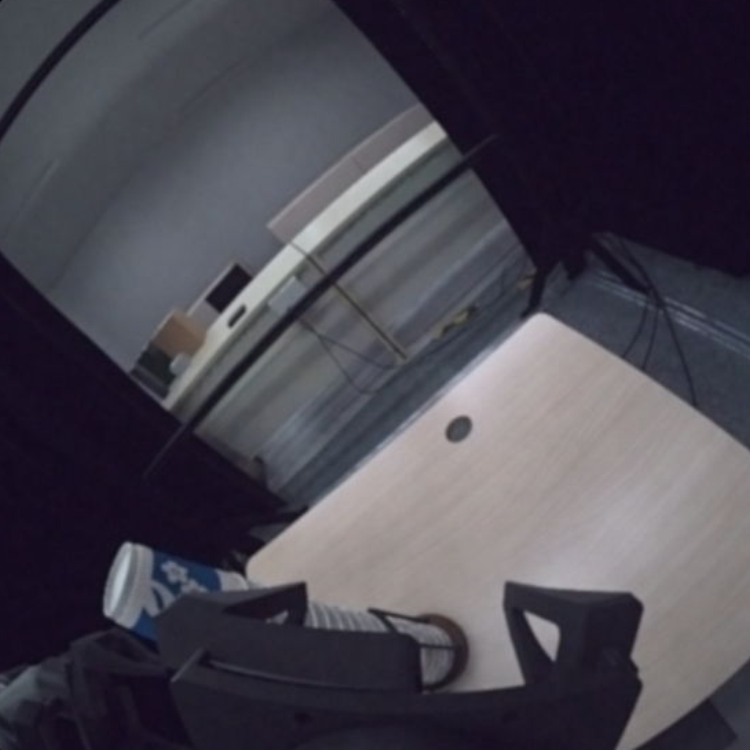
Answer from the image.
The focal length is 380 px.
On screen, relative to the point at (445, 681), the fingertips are higher.
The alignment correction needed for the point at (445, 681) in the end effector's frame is 4.7 cm to the right and 24.8 cm down.
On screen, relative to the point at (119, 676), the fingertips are higher.
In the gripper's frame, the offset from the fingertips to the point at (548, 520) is 17.5 cm to the right, 6.4 cm down and 27.1 cm forward.
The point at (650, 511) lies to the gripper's right.
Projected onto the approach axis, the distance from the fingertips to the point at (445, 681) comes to 20.3 cm.
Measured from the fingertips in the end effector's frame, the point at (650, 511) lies 27.4 cm to the right, 4.2 cm down and 19.5 cm forward.
